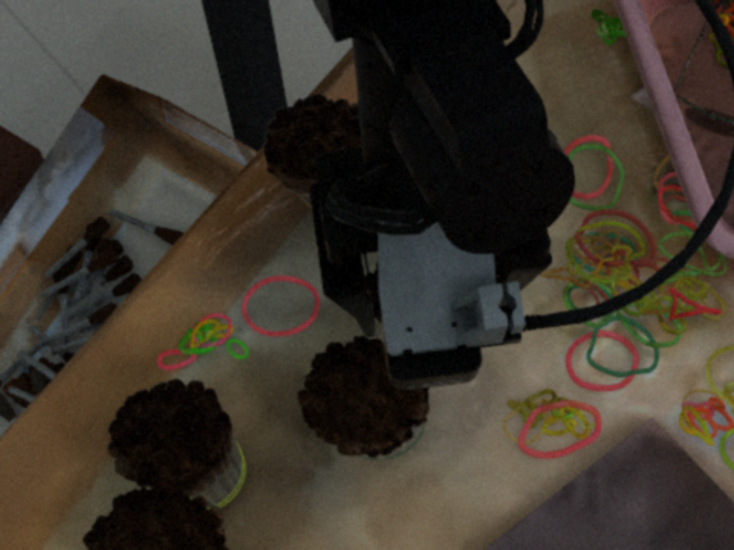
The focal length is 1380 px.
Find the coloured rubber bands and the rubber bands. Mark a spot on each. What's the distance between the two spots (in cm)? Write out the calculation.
Coloured rubber bands: pixel (606, 274), depth ≈ 76.5 cm
Rubber bands: pixel (207, 330), depth ≈ 76.4 cm
Difference in the image plane ≈ 22.3 cm
Depth difference = 76.5 - 76.4 = 0.1 cm
Straight-line distance = sqrt(difference in the image plane^2 + depth difference^2) = sqrt(22.3^2 + 0.1^2) = 22.3 cm
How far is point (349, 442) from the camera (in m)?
0.675
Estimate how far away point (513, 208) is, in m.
0.544
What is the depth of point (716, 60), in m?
0.832
